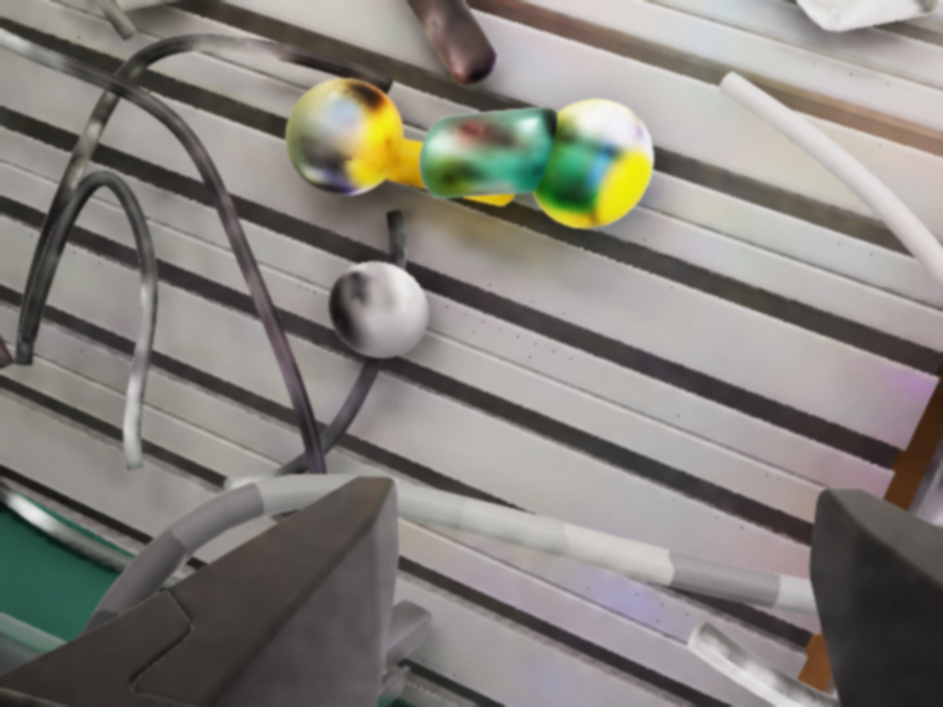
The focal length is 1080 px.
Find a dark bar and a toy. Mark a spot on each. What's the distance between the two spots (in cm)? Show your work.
Dark bar: at (481, 59), depth: about 32.8 cm
Toy: at (593, 165), depth: about 30.2 cm
Difference in the image plane: about 4.8 cm
Depth difference = 32.8 - 30.2 = 2.6 cm
Straight-line distance = sqrt(difference in the image plane^2 + depth difference^2) = sqrt(4.8^2 + 2.6^2) = 5.5 cm
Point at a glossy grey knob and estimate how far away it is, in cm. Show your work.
Position in the image: (363, 295)
Edge pixels: (328, 310), (428, 310)
Span in the image = 428 - 328 = 100 px
Real span: about 3.0 cm
Distance = focal length * real span / span in the image = 1080 * 3.0 / 100 = 32.4 cm
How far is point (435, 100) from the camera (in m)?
0.347
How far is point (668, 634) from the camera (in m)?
0.326
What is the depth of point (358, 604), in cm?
9.3
